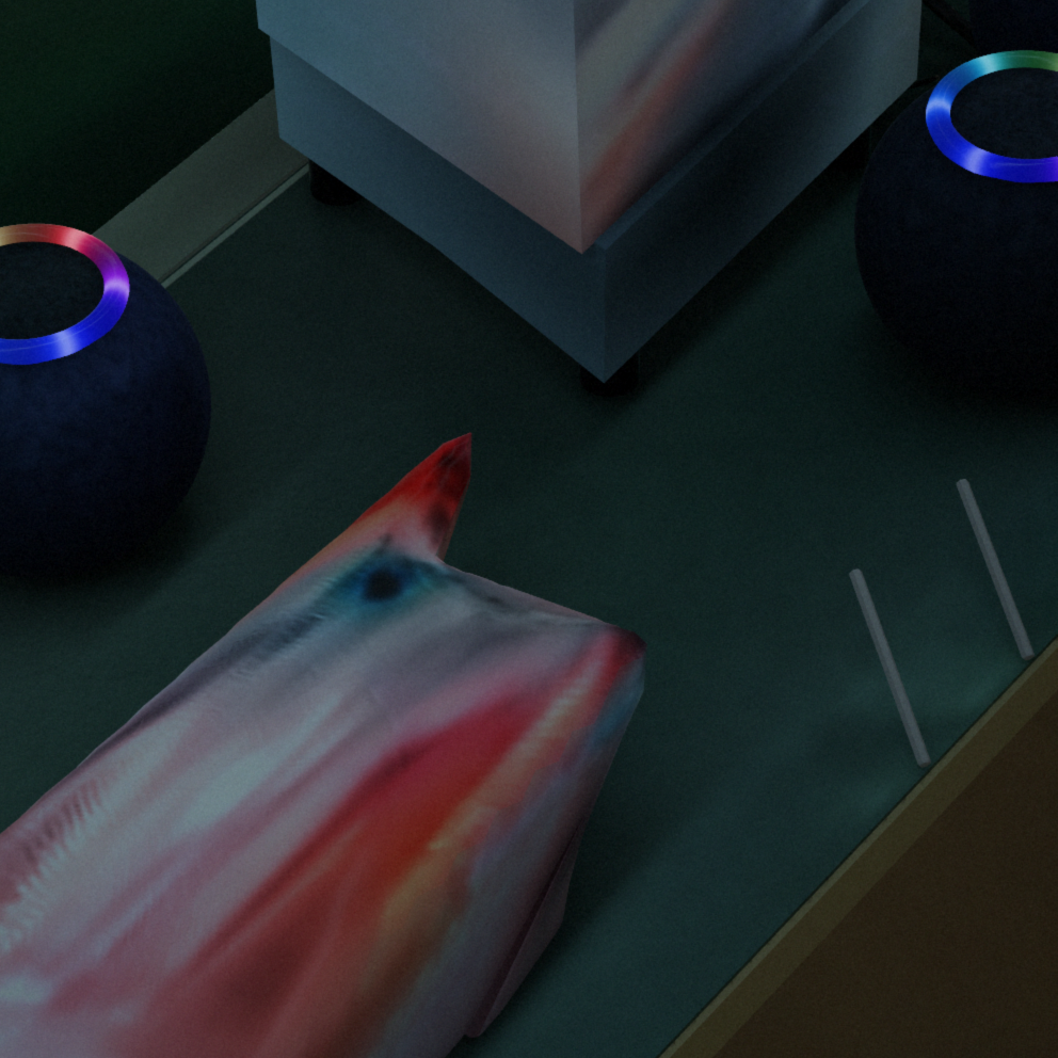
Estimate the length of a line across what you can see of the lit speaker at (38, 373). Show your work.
Physical span ≈ 13.3 cm
Edges: (36, 577), (40, 224)
Span in pixels = √((40 - 36)² + (577 - 224)²) = 353 px
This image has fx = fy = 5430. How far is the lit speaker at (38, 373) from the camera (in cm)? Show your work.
Depth = focal length × physical span / span in pixels = 5430 × 13.3 / 353 = 204.6 cm
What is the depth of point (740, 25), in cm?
210.2
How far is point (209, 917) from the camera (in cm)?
182.4
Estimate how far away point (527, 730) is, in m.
1.886
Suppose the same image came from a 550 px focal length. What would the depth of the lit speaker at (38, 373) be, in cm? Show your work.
Depth = focal length × physical span / span in pixels = 550 × 13.3 / 353 = 20.7 cm
